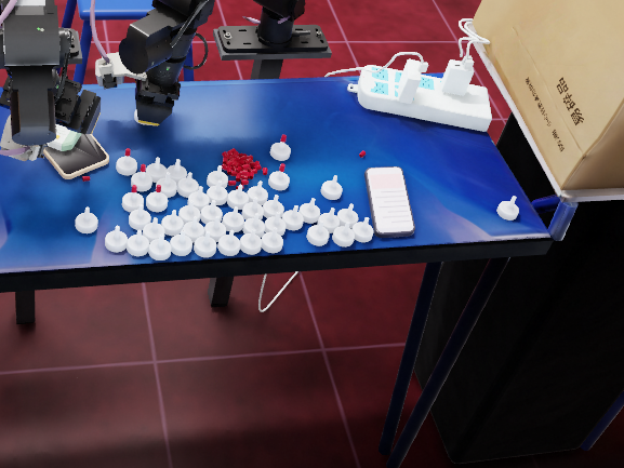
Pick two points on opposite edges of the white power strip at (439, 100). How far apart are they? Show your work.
True span ≈ 23.6 cm
Endpoints: (356, 84), (490, 110)
Span in the image = sqrt((490 - 356)^2 + (110 - 84)^2) = 136 px
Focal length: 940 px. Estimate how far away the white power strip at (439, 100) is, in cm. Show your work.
Depth = focal length * true span / span in the image = 940 * 23.6 / 136 = 163.1 cm
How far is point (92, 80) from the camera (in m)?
2.820
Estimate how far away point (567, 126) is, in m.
1.398
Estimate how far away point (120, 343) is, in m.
2.150
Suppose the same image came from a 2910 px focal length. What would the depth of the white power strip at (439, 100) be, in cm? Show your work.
Depth = focal length * true span / span in the image = 2910 * 23.6 / 136 = 505.0 cm
